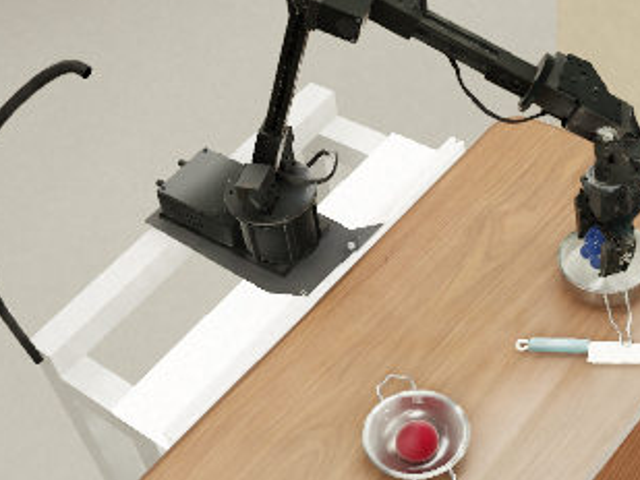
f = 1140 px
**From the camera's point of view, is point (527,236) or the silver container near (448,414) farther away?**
Point (527,236).

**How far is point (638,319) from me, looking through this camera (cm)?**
Approximately 113.9 centimeters.

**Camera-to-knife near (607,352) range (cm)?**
Approximately 111.0 centimeters.

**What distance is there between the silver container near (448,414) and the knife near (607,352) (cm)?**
Approximately 17.1 centimeters.

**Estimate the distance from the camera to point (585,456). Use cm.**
Approximately 103.9 centimeters.

